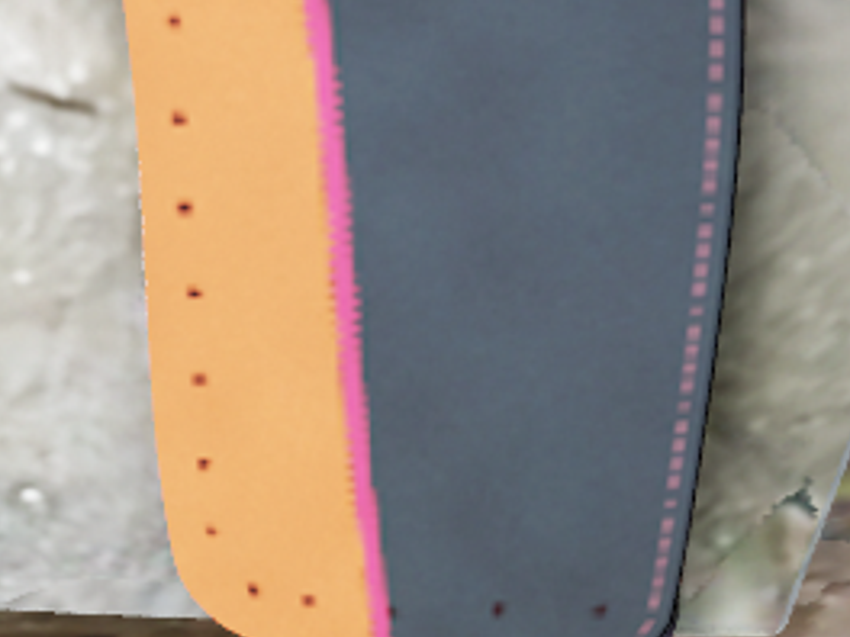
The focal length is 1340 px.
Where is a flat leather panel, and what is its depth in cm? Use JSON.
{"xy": [523, 184], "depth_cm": 15.8}
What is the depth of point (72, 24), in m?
0.155
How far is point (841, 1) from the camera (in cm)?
15.3
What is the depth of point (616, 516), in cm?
17.6
